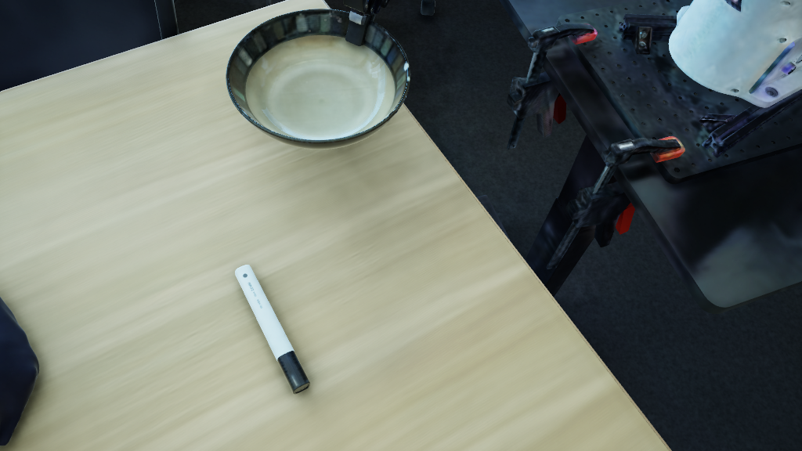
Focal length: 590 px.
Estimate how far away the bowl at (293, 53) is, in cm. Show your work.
Physical span ≈ 20.1 cm
Edge pixels: (225, 79), (410, 79)
Span in pixels = 410 − 225 = 185 px
Depth = focal length × physical span / span in pixels = 590 × 20.1 / 185 = 64.1 cm
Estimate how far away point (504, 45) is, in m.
1.895
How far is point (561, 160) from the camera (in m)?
1.668
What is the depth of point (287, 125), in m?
0.664
